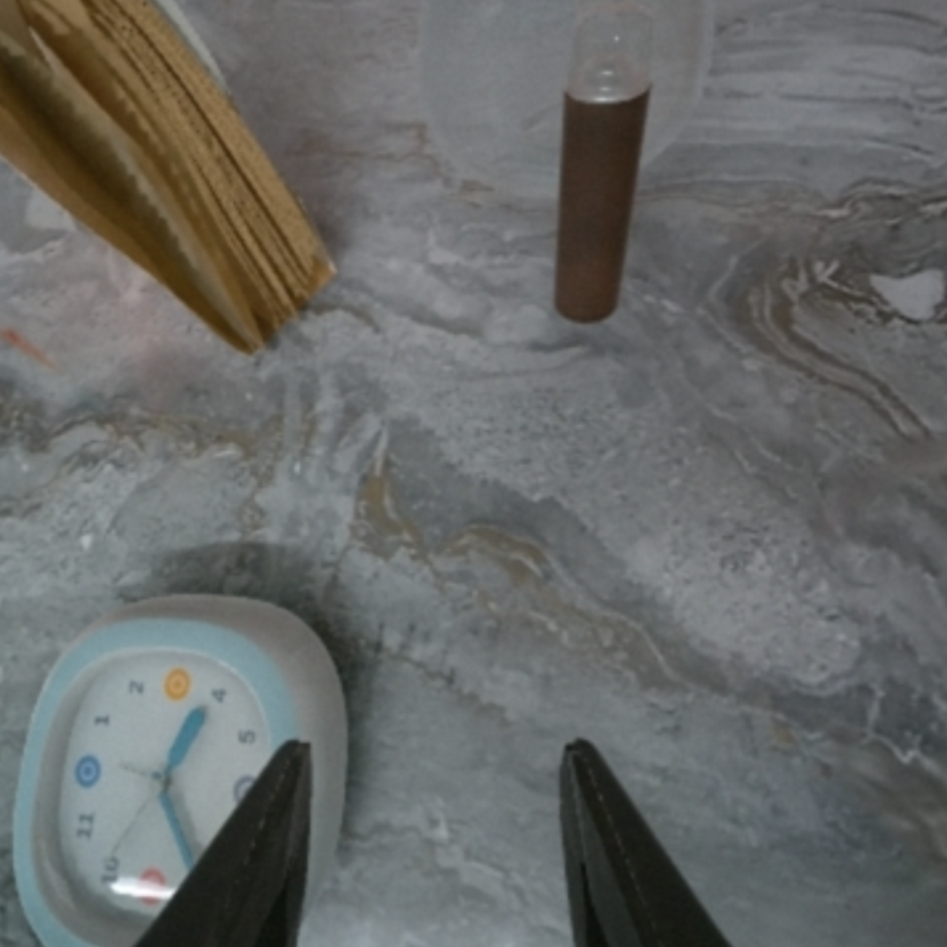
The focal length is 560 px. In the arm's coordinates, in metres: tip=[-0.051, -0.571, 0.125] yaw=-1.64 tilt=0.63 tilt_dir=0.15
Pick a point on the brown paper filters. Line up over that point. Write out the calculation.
Brown paper filters: pixel (112, 99)
Going straight down, the gripper lands at: (485, 655)
Error right in the image ≈ -0.108 m
Error up in the image ≈ 0.170 m
Image right, in the arm's axes = (cos(yaw), sin(yaw)) = (cos(-1.64), sin(-1.64)) = (-0.069, -0.998)
Image up, in the arm's axes = (-sin(yaw), cos(yaw)) = (0.998, -0.069)
Move = error right × image right + error up × image up = -0.108 × (-0.069, -0.998) + 0.170 × (0.998, -0.069) = (0.177, 0.096) m
New position = tip + move = (-0.051, -0.571) + (0.177, 0.096) = (0.126, -0.475) m
Distance to move = √(0.177² + 0.096²) = 0.201 m
Lined up before the move (within 0.02 m)? 0.201 ≥ 0.02, so no
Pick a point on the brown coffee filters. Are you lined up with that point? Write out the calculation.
Brown coffee filters: pixel (62, 118)
Going straight down, the gripper lands at: (485, 655)
Error right in the image ≈ -0.135 m
Error up in the image ≈ 0.175 m
Image right, in the arm's axes = (cos(yaw), sin(yaw)) = (cos(-1.64), sin(-1.64)) = (-0.069, -0.998)
Image up, in the arm's axes = (-sin(yaw), cos(yaw)) = (0.998, -0.069)
Move = error right × image right + error up × image up = -0.135 × (-0.069, -0.998) + 0.175 × (0.998, -0.069) = (0.184, 0.123) m
New position = tip + move = (-0.051, -0.571) + (0.184, 0.123) = (0.133, -0.448) m
Distance to move = √(0.184² + 0.123²) = 0.221 m
Lined up (within 0.02 m)? 0.221 ≥ 0.02, so no
